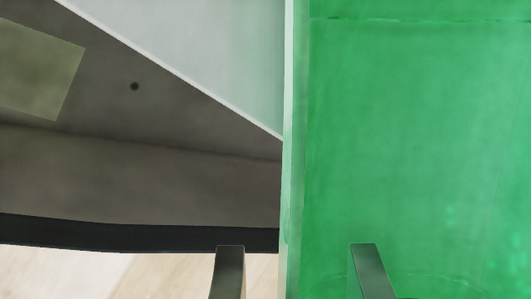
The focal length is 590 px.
I need to point straight at the spot at x=504, y=158. How much left/right, how much up/down? A rough figure will do. Relative to where the gripper currently aims, the spot at x=504, y=158 lies 2 inches to the right and 1 inch up.
Would the spot at x=276, y=224 remain out ahead of the end effector after it moves 8 inches forward? Return a boolean. false
Estimate the camera's range to the spot at x=309, y=234. A rough figure will do. The spot at x=309, y=234 sits 7 inches from the camera.
So if I just push forward from here, do I pass within 0.9 inches of the spot at x=276, y=224? Return a boolean. false
What's the z-distance of the spot at x=504, y=158 from the camera? A rough figure will do. The spot at x=504, y=158 has a depth from the camera of 6 inches.
